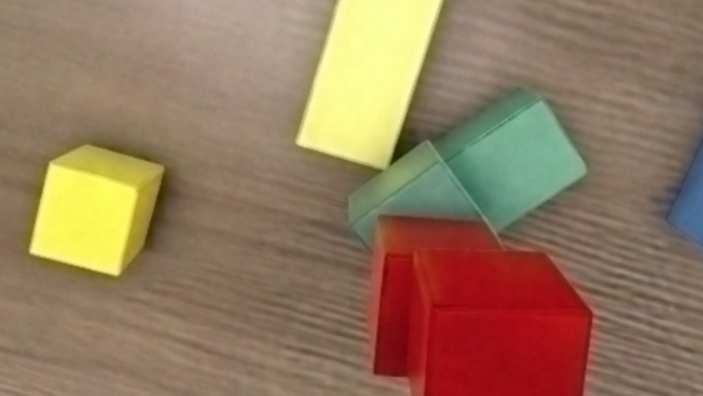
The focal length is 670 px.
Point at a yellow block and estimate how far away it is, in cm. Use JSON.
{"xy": [77, 220], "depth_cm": 20.4}
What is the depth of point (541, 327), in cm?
11.7
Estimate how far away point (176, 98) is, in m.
0.23
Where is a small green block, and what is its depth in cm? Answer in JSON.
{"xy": [421, 191], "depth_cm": 17.2}
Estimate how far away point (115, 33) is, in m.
0.22
